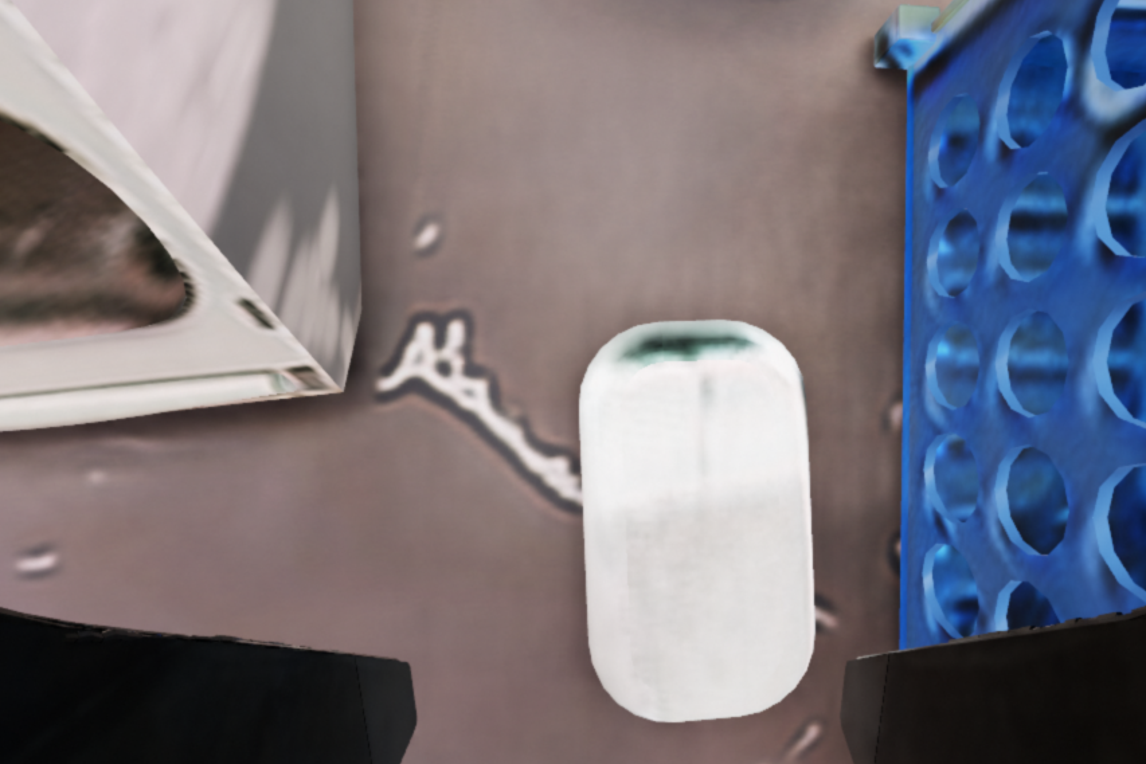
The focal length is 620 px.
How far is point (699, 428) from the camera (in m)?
0.158
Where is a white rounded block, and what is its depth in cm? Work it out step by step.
Location: (667, 623)
Edge pixels: (689, 321), (704, 719)
Apparent span = √((704 − 689)² + (719 − 321)²) = 398 px
True span ≈ 10.2 cm
Distance = focal length × true span / apparent span = 620 × 10.2 / 398 = 15.9 cm
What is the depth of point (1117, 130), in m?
0.108
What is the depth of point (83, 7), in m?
0.085
